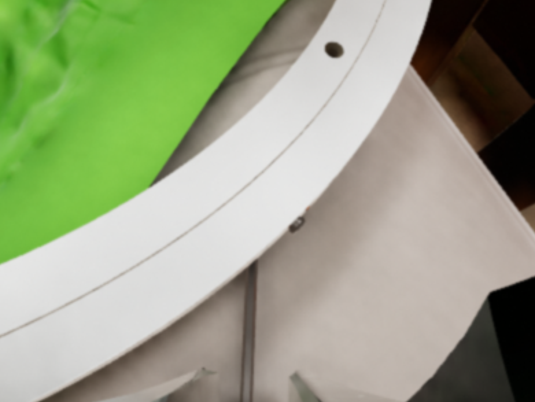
Teleop check: in the wrist view, should I jog up or down to line up with the spot at (15, 113), and how far?
Answer:
About 4.6 cm up.
How far is it from the fingertips to the spot at (376, 22)?
Answer:
Around 10.3 cm to the spot at (376, 22).
Estimate how much forward motion is left before the fingertips come level with the spot at (15, 113).
Answer:
7.9 cm.
does the gripper need to shift left to line up with the spot at (15, 113)
Yes or no?
Answer:
yes
